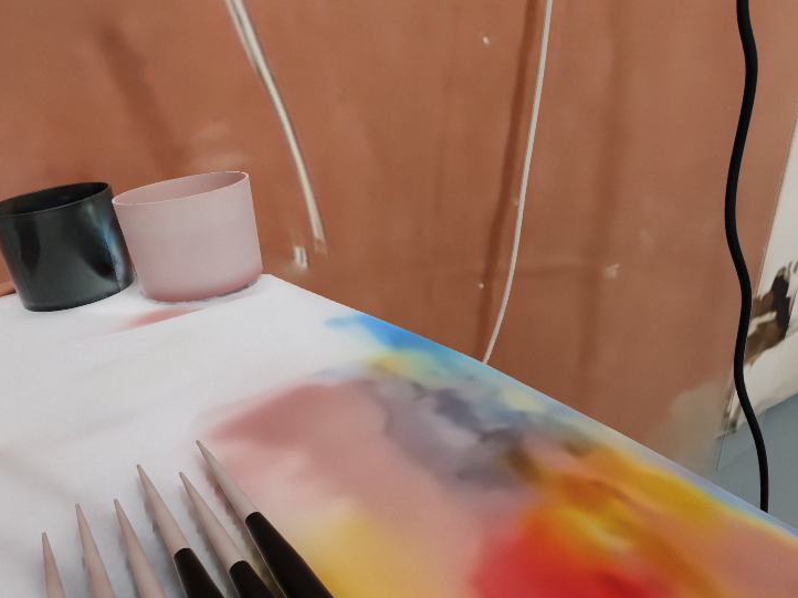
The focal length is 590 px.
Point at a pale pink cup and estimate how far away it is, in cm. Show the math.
Pixel: (203, 227)
Endpoints: (128, 250), (256, 225)
Apparent size = √((256 − 128)² + (250 − 225)²) = 130 px
True size ≈ 6.6 cm
Distance from the camera = focal length × true size / apparent size = 590 × 6.6 / 130 = 30.0 cm
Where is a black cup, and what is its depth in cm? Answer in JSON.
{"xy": [49, 232], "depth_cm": 29.4}
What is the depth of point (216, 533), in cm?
13.3
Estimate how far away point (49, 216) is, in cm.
29.0
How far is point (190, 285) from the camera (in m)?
0.293
